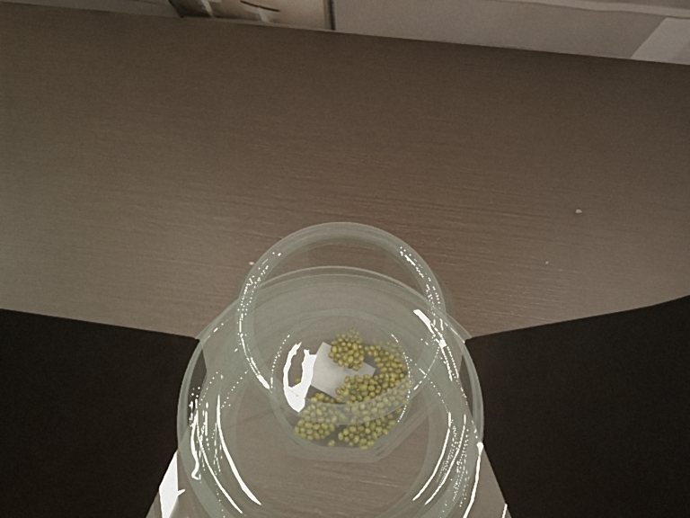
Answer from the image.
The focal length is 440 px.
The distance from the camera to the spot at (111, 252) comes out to fourteen inches.
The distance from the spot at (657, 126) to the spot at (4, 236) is twenty-four inches.
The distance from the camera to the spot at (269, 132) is seventeen inches.
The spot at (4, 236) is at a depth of fifteen inches.
